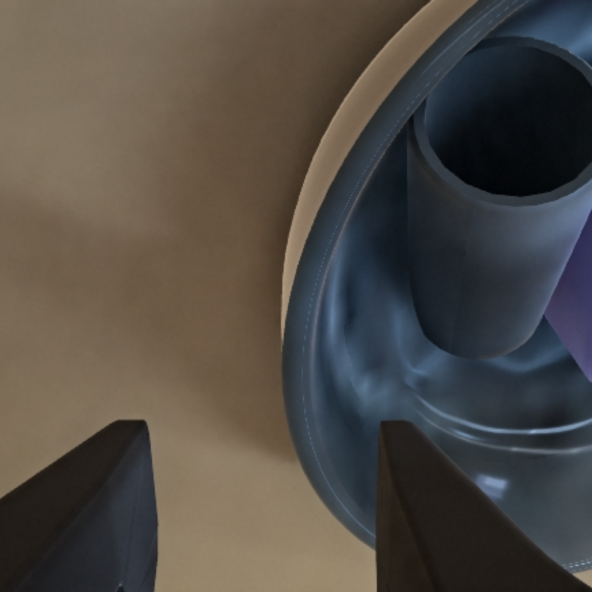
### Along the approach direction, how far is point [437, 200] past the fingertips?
0.016 m

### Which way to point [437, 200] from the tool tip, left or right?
right

